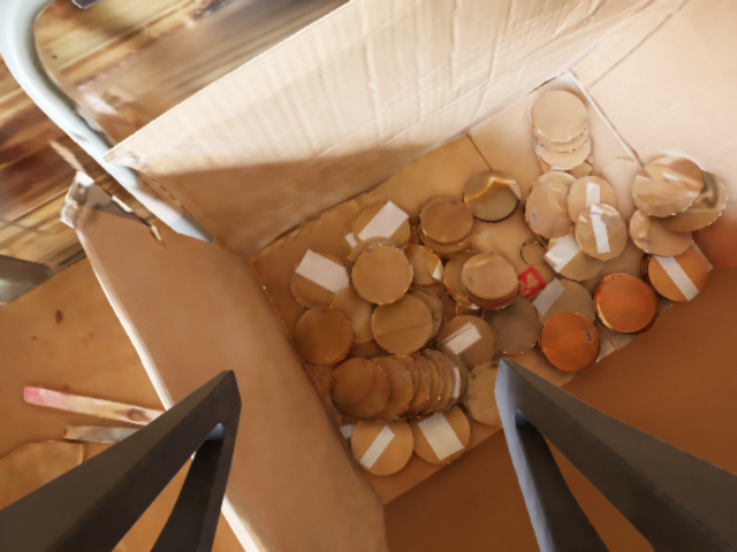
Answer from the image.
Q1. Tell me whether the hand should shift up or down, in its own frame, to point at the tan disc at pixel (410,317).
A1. down

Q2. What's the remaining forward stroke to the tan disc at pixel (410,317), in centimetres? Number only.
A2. 17.6

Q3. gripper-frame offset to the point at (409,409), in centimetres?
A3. 3.6 to the right, 15.6 down, 13.1 forward

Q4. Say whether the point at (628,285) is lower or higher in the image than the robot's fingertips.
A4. Higher.

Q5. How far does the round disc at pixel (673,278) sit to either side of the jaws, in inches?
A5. 10.4 to the right

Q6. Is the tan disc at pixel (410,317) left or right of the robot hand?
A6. right

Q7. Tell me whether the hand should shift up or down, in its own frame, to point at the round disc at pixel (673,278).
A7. down

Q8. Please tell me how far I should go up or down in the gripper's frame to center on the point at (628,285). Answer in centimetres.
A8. 8.1 down

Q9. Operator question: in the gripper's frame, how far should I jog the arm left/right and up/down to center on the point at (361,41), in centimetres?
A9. 0.1 to the right, 9.3 up

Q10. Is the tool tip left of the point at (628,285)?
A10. Yes.

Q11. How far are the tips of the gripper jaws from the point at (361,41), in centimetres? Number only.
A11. 17.5

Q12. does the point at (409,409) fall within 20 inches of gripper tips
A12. Yes.

